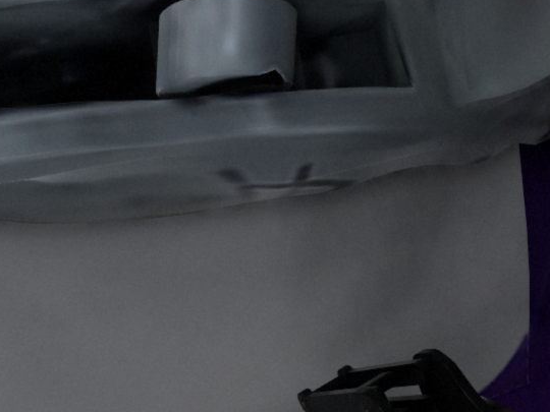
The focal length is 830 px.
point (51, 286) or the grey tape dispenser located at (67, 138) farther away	point (51, 286)
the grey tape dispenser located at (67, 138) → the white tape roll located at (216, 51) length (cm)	4.7
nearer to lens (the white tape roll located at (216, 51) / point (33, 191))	white tape roll located at (216, 51)
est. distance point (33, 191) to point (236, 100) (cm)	8.6
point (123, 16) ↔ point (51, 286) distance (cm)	10.8
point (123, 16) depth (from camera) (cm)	24.9
